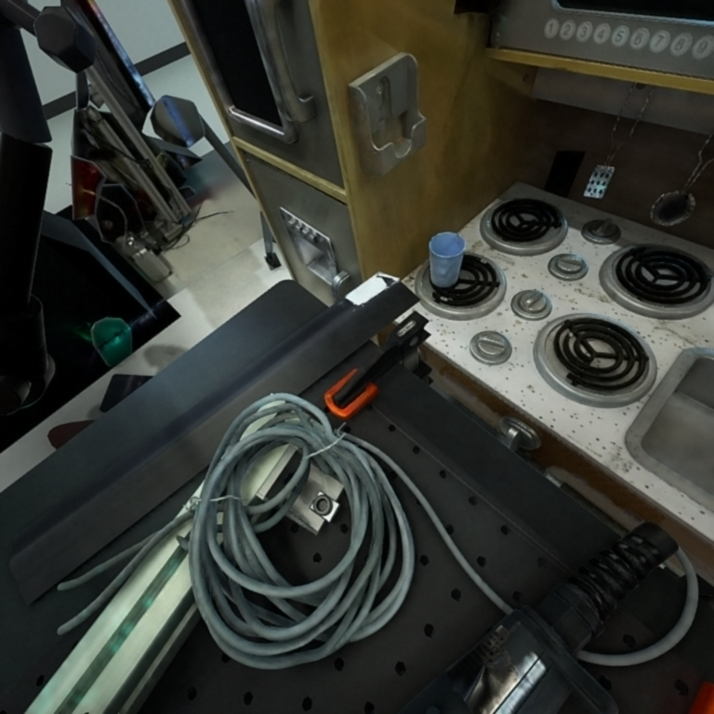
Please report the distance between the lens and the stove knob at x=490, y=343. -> Its depth is about 17.6 in.
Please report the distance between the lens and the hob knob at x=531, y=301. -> Its depth is about 18.4 in.
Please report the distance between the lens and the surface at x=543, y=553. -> Its depth is about 8.3 in.
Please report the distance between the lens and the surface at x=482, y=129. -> Its depth is about 18.7 in.
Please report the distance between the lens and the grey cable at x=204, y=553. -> Its depth is about 7.4 in.
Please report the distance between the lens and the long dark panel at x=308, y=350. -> Its depth is about 12.7 in.
